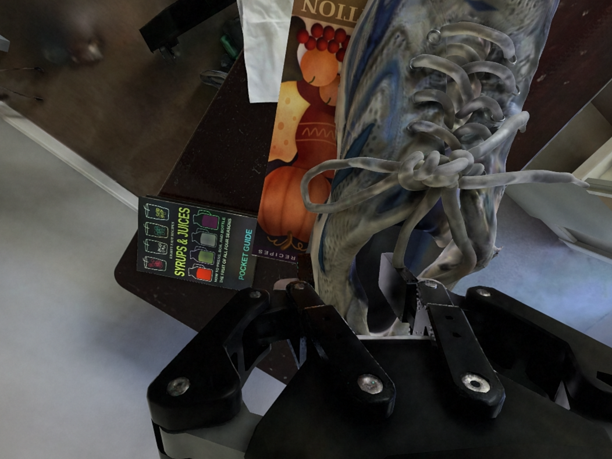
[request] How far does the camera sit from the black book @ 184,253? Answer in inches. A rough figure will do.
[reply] 21 in.
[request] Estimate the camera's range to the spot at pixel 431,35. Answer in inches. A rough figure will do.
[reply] 6 in.
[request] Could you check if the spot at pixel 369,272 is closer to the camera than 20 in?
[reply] Yes.
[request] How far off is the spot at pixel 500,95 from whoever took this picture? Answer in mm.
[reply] 155 mm.
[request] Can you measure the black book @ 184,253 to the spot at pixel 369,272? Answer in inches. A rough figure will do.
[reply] 16 in.
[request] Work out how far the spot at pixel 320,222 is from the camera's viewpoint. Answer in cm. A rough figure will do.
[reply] 21 cm.
